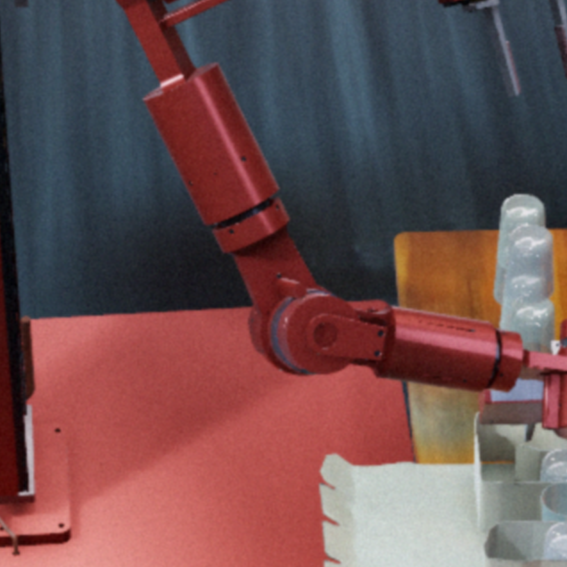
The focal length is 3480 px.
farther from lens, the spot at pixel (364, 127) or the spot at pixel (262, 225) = The spot at pixel (364, 127)
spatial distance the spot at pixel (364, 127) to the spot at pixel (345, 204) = 0.17 m
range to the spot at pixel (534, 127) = 4.52 m
